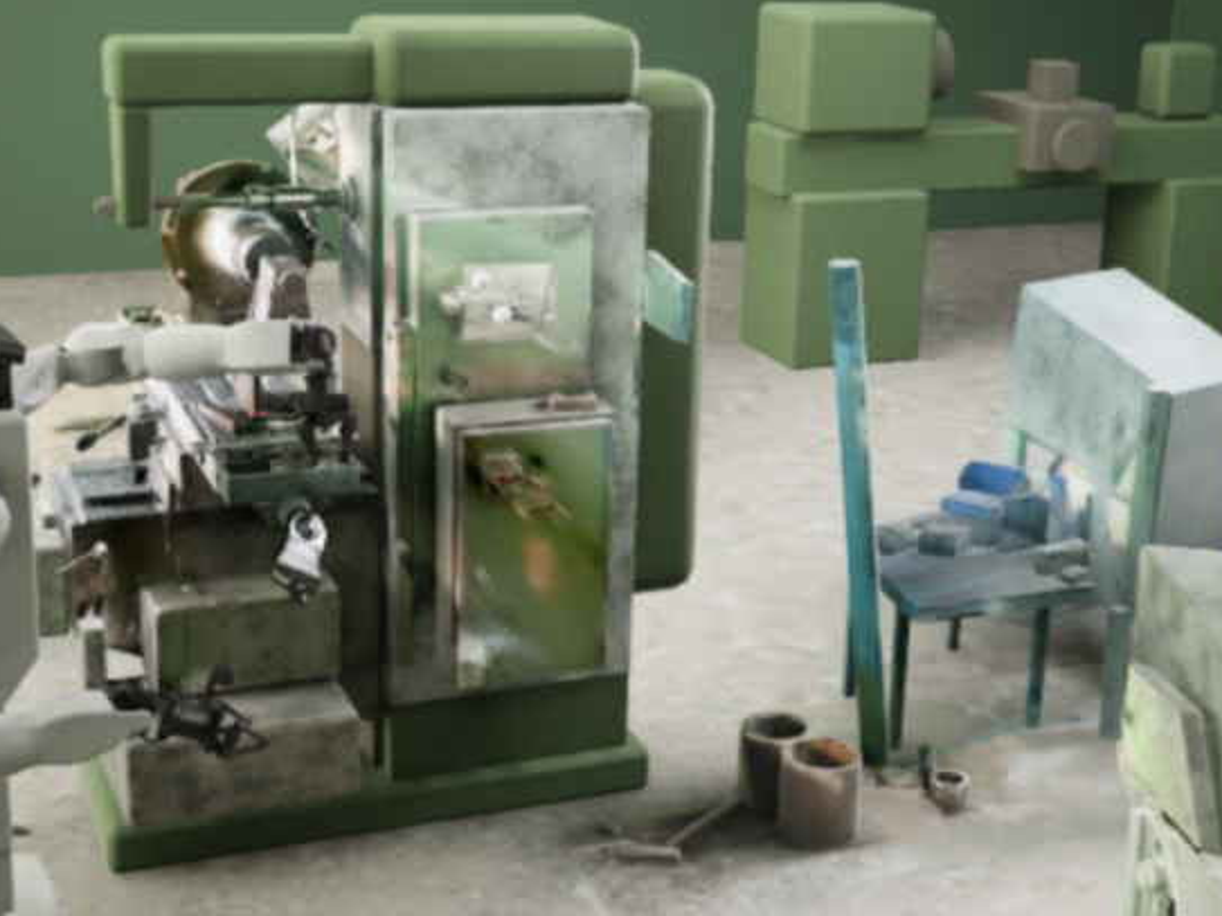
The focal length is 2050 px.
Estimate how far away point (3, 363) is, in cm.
331.1
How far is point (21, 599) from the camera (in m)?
3.368
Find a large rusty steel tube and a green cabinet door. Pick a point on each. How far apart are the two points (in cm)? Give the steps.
Large rusty steel tube: pixel (809, 788), depth ~ 444.9 cm
Green cabinet door: pixel (559, 541), depth ~ 422.2 cm
Difference in the image plane ~ 76.6 cm
Depth difference = 444.9 - 422.2 = 22.7 cm
Total distance = sqrt(difference in the image plane**2 + depth difference**2) = sqrt(76.6**2 + 22.7**2) = 79.9 cm
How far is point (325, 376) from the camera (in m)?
3.739
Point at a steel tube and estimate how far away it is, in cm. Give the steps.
Pixel: (764, 773)
Edge pixels: (744, 795), (785, 713)
Apparent size = sqrt((785 - 744)**2 + (795 - 713)**2) = 92 px
Actual size ~ 21.2 cm
Depth = focal length * actual size / apparent size = 2050 * 21.2 / 92 = 472.4 cm
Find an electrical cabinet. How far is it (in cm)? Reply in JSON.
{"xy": [473, 421], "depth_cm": 410.9}
